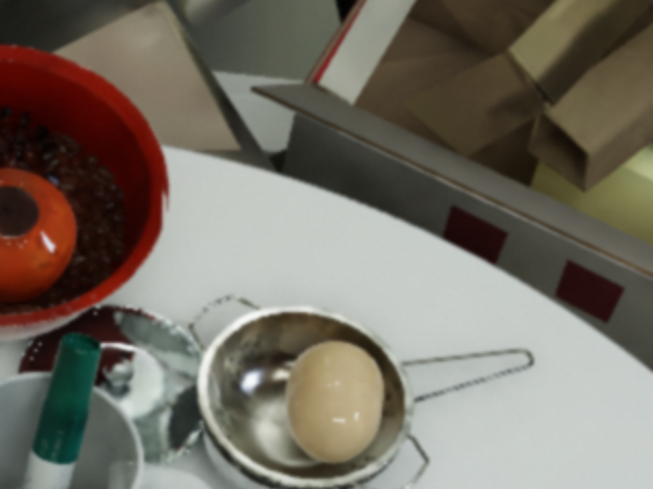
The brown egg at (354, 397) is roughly 0.04 metres across.
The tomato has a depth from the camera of 1.27 metres.
